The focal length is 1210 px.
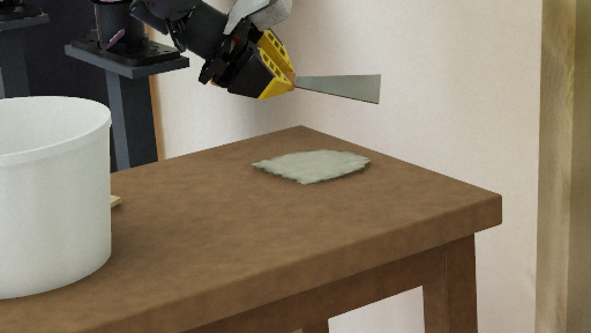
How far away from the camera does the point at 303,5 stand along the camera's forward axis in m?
1.992

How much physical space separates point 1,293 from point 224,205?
0.882ft

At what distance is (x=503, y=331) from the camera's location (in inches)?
66.85

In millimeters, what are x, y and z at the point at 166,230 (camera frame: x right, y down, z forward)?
(-124, 62, 1165)

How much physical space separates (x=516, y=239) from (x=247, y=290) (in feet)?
2.241

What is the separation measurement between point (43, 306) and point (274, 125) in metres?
1.171

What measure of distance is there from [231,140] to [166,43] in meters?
0.281

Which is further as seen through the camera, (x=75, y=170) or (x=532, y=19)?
(x=532, y=19)

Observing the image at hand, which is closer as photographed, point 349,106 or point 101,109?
point 101,109

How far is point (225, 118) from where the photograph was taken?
2309mm

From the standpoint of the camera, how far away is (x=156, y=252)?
3.649ft

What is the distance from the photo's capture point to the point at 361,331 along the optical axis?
2017 millimetres

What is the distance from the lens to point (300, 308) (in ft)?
3.681

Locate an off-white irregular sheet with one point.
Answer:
(296, 168)

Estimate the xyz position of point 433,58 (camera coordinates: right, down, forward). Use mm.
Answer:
(196, -153, 1721)

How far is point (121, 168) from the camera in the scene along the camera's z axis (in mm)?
1628

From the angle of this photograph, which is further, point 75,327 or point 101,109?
point 101,109

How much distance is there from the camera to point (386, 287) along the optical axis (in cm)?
117.4

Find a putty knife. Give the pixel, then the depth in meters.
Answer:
(356, 90), 1.411 meters
